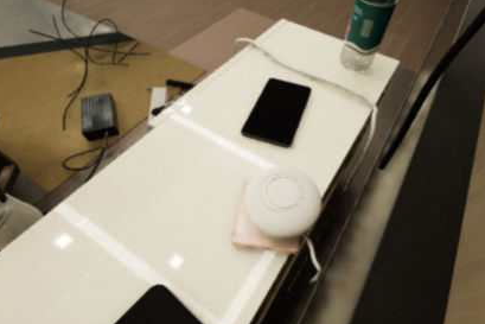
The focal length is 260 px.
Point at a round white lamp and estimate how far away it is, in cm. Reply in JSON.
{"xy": [287, 205], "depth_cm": 28.1}
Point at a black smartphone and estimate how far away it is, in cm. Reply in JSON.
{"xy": [269, 112], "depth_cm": 44.7}
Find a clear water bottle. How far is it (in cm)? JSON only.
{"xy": [363, 37], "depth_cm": 47.4}
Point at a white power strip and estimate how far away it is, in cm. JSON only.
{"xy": [158, 102], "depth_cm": 101.8}
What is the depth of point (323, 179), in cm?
38.3
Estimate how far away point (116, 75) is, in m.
1.14
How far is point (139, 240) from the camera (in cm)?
31.6
